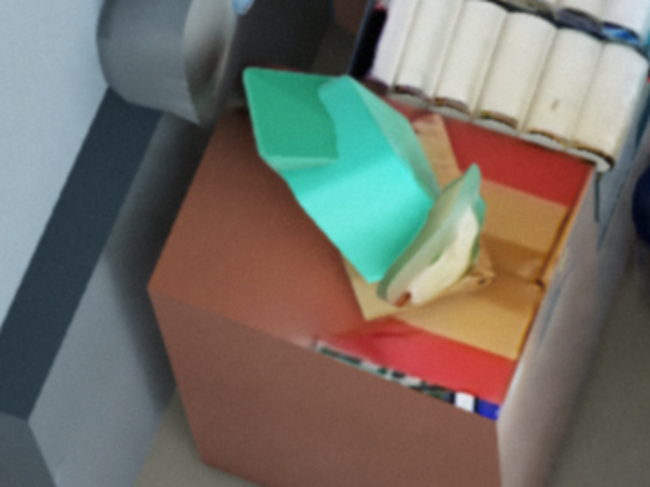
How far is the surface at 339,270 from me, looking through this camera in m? Roughly 2.87 m
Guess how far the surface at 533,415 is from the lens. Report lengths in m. Roughly 3.01 m
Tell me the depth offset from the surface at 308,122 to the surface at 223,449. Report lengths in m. Roughly 0.43 m
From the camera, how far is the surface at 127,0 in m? Roughly 2.84 m
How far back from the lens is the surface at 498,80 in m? Roughly 2.90 m
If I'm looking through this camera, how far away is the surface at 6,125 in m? Roughly 2.73 m
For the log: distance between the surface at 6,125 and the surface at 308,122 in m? Roughly 0.22 m
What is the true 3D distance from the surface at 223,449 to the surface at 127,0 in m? Roughly 0.52 m
